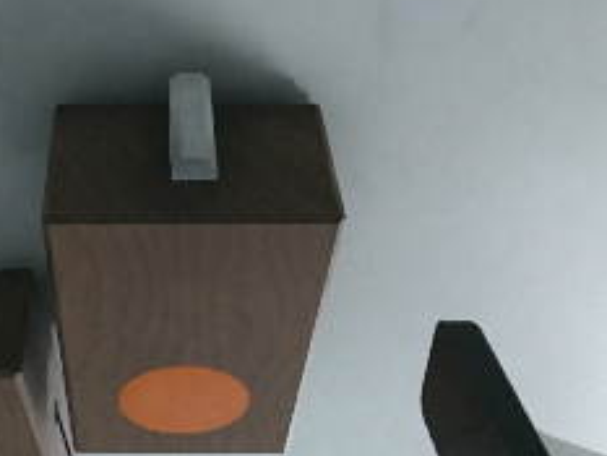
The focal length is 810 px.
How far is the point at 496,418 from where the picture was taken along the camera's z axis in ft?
0.413

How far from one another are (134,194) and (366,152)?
0.061 meters

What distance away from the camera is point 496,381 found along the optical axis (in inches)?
5.22

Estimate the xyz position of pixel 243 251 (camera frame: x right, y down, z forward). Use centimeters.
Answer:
(-1.2, 0.4, 15.4)

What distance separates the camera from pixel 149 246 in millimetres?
150

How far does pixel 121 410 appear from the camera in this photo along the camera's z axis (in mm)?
193

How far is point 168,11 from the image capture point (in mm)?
151

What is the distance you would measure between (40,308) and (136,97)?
7.3 cm

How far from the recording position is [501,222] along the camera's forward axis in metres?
0.212

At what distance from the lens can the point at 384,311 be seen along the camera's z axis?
9.27 inches

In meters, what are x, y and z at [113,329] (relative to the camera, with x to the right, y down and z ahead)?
(-0.041, 0.021, 0.168)

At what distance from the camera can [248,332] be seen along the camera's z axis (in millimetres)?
174

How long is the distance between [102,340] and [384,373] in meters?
0.113

